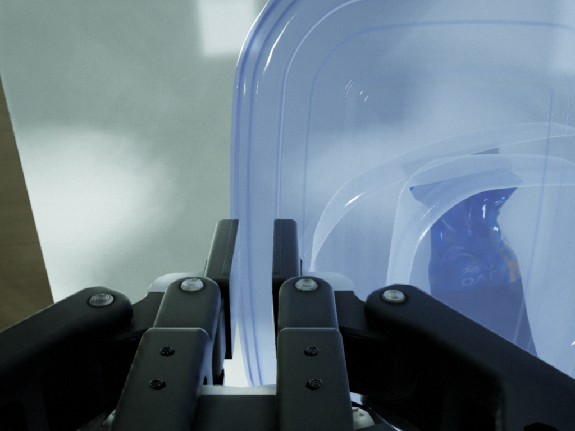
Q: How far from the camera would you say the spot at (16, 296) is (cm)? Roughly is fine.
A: 132 centimetres from the camera.
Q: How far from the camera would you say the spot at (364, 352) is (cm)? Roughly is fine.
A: 14 centimetres from the camera.
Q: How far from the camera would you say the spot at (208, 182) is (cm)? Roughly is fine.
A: 29 centimetres from the camera.
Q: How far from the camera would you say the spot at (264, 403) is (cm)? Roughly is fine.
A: 11 centimetres from the camera.
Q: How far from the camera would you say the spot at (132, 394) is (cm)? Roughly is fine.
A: 10 centimetres from the camera.
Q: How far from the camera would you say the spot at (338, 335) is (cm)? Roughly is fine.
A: 12 centimetres from the camera.
